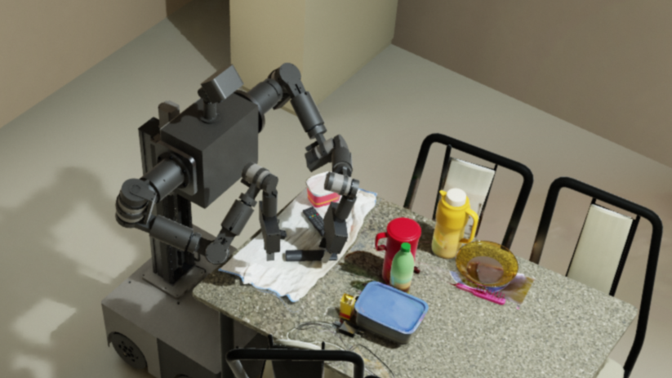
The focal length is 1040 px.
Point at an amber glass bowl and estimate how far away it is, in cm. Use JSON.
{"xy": [478, 258], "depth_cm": 353.3}
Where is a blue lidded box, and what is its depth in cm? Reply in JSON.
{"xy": [389, 300], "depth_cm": 331.2}
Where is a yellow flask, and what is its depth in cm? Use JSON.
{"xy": [456, 224], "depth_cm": 340.8}
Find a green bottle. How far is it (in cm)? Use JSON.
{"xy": [402, 266], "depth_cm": 326.2}
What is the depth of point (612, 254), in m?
3.44
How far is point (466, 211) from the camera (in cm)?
338.3
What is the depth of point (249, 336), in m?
3.88
